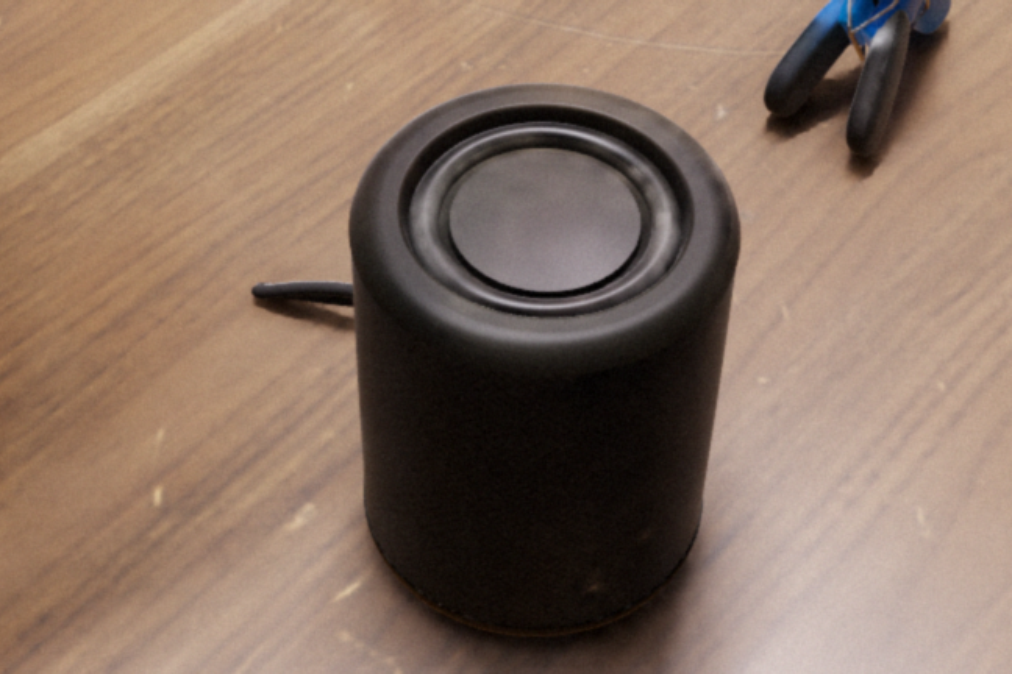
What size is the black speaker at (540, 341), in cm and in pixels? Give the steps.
Physical size ≈ 12.2 cm
Edges: (427, 110), (662, 588)
Apparent size = √((662 - 427)² + (588 - 110)²) = 533 px
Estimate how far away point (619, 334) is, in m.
0.41
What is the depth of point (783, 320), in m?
0.55
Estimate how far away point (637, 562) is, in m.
0.47
